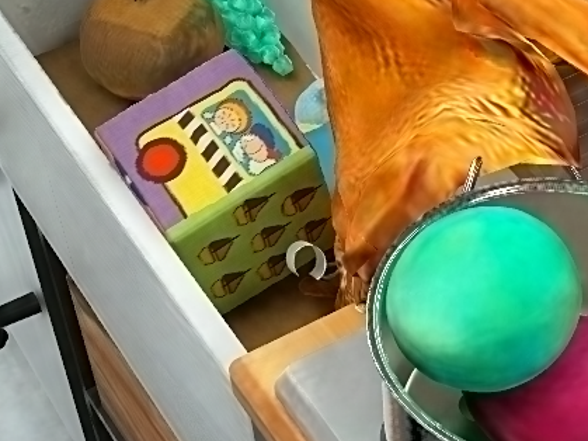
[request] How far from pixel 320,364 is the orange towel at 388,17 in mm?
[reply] ~137 mm
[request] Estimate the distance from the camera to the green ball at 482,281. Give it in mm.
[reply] ~530 mm
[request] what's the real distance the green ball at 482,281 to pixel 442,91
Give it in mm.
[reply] ~109 mm
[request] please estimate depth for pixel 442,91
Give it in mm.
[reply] ~617 mm
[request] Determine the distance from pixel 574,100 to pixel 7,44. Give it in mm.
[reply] ~284 mm
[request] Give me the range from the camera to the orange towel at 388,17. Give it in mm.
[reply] ~656 mm
